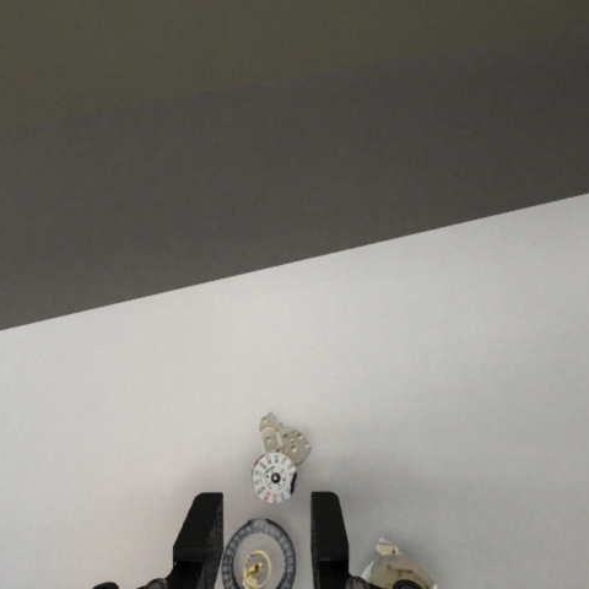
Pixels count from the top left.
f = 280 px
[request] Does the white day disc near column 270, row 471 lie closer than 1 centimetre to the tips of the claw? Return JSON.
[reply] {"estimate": false}
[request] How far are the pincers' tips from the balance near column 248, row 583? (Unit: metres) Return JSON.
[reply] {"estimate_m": 0.032}
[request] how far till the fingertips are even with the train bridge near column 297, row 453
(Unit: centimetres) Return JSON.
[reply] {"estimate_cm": 2.8}
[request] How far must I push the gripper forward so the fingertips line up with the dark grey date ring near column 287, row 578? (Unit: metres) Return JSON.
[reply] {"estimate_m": 0.013}
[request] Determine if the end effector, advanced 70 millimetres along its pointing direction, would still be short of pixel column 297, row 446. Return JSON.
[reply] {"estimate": false}
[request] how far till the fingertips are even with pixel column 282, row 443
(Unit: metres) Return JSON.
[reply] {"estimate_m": 0.030}
